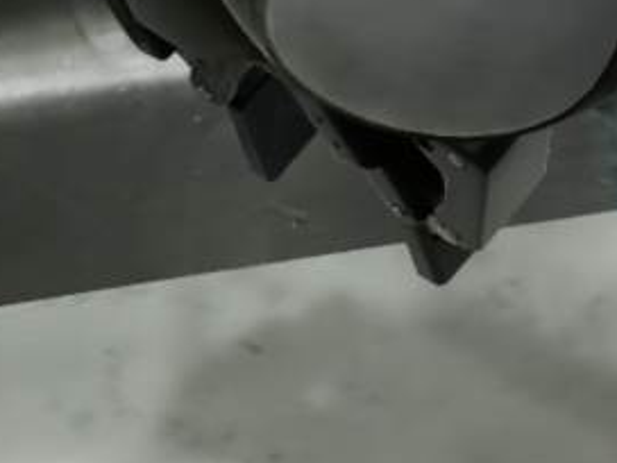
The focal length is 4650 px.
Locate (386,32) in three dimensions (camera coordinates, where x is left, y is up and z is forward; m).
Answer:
(-0.014, 0.036, 0.852)

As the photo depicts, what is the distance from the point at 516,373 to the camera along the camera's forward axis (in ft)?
3.899

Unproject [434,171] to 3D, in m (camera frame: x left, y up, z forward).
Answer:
(-0.030, 0.014, 1.119)

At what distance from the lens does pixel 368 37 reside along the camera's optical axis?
855mm

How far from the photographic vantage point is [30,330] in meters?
1.222

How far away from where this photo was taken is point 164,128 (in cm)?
163.6

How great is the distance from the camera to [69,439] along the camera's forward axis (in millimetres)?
1191

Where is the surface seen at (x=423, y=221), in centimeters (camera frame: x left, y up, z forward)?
(-2.8, 0.2, 112.3)

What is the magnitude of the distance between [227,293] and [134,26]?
102mm

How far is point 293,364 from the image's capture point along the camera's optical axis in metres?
1.201

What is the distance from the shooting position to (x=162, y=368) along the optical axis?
3.954 ft

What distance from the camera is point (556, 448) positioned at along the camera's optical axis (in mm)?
1167

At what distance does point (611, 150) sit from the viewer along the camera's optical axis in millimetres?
1607
